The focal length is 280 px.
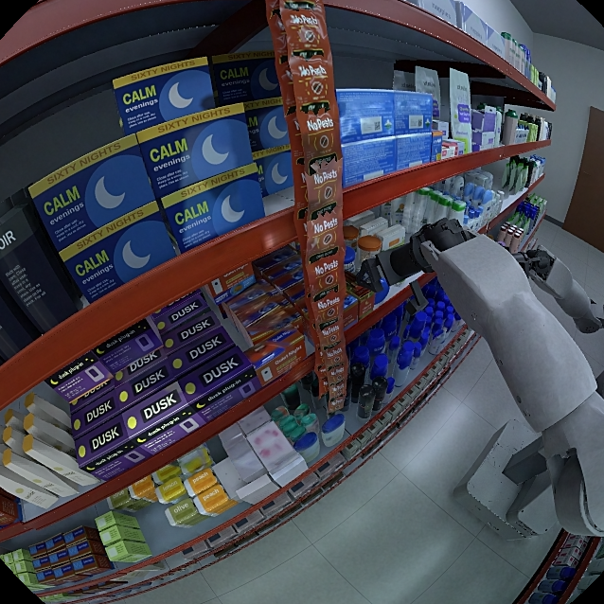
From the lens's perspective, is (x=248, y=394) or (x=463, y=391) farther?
(x=463, y=391)

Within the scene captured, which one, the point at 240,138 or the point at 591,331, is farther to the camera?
the point at 591,331

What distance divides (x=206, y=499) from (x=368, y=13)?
1.005m

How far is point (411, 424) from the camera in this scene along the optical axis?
1.421m

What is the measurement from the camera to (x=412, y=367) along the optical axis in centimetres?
86.3

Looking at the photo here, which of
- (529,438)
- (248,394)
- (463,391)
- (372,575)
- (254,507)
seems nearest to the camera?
(248,394)

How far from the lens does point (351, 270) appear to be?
2.318 feet

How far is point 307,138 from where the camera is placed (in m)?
0.258

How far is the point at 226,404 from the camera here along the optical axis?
0.477 metres

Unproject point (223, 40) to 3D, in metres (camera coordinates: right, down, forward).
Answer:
(-0.130, -0.423, 0.293)

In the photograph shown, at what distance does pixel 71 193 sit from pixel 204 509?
707mm

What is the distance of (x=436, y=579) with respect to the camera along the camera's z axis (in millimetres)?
734

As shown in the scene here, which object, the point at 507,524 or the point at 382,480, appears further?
the point at 382,480

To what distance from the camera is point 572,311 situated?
58.6cm

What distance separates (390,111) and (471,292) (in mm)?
303

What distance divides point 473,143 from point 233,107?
0.701 meters

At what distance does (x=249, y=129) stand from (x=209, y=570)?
1757 millimetres

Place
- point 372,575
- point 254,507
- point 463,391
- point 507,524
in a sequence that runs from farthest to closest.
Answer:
point 463,391
point 372,575
point 507,524
point 254,507

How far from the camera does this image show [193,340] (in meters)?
0.523

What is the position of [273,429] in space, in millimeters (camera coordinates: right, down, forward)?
(-70, 306, 616)

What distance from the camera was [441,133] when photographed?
0.452 meters

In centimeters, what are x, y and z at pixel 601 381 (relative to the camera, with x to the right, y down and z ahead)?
(93.8, 25.4, 47.3)

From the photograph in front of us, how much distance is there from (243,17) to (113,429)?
2.261 ft
